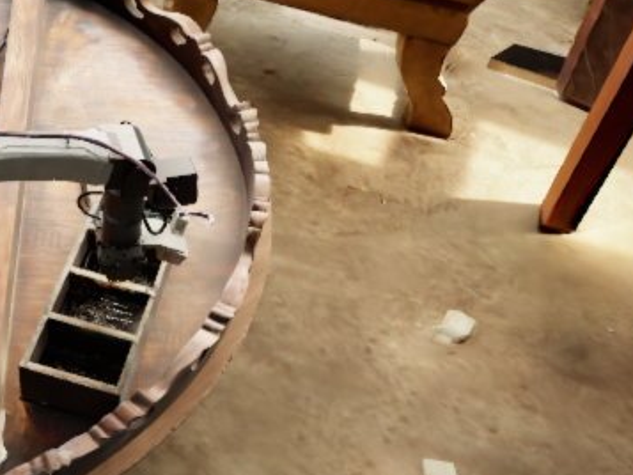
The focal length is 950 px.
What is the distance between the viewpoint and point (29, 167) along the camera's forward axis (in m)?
1.16

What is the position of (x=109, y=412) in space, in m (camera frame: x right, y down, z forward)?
(-0.303, 0.255, 1.369)

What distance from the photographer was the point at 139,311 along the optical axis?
1458 mm

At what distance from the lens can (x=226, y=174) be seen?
1782 mm

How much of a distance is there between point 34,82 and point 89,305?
55.0 centimetres

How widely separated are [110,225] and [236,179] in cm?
49.0

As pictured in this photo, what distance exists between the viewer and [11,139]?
1148 millimetres

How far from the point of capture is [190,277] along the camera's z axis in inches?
63.29

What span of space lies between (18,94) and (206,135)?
36.4 centimetres

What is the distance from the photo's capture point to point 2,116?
1.64 m

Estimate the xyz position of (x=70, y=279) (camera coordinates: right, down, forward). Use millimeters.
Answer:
(-385, 65, 1461)

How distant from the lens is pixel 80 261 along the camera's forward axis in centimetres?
152.2

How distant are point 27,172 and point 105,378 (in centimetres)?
37.5

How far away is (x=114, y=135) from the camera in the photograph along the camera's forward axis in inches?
48.38

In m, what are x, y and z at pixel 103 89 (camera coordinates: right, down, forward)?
(-0.422, -0.293, 1.862)

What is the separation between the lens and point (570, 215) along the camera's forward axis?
8.118 ft
